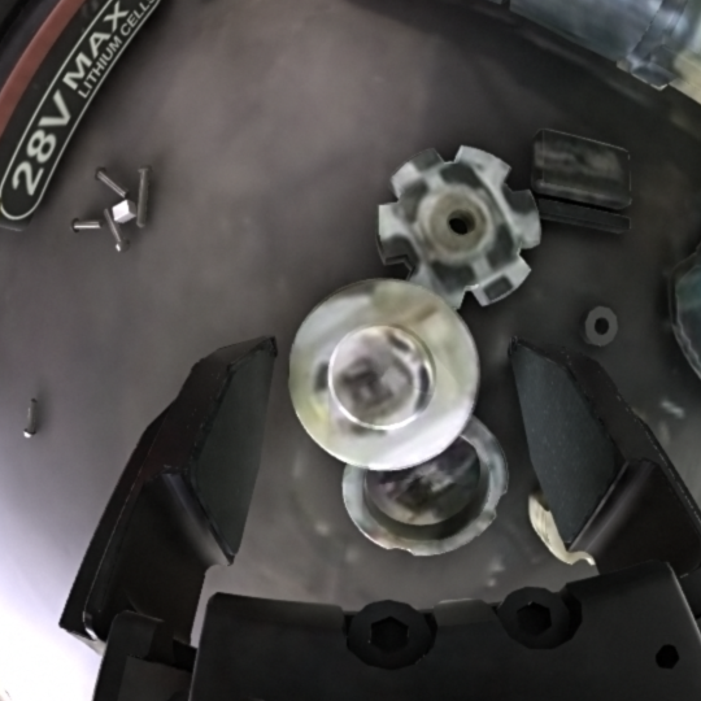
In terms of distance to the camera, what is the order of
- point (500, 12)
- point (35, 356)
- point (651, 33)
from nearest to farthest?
point (651, 33) < point (500, 12) < point (35, 356)

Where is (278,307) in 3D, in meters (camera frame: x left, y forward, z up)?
(0.019, 0.106, 0.011)

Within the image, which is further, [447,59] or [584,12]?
[447,59]

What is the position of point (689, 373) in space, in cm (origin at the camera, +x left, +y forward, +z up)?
(-10.6, 9.9, -1.1)

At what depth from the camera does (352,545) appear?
0.111 meters

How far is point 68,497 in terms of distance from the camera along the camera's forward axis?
118 millimetres

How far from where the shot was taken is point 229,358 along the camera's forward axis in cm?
7.7

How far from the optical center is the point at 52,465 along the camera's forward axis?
0.117 m

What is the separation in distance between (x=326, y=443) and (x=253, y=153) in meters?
0.079

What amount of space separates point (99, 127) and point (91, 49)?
27mm

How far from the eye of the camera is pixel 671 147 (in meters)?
0.093

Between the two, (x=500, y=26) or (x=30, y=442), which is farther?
(x=30, y=442)

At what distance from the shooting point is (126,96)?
0.104 metres

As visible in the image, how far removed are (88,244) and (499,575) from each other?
16.2 cm

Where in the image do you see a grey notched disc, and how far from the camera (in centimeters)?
(422, 236), 9.4 centimeters

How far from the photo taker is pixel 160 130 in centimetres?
10.4

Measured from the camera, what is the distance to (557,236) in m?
0.099

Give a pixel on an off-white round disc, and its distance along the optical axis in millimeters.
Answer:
(409, 381), 94 millimeters

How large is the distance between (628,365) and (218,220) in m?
0.124
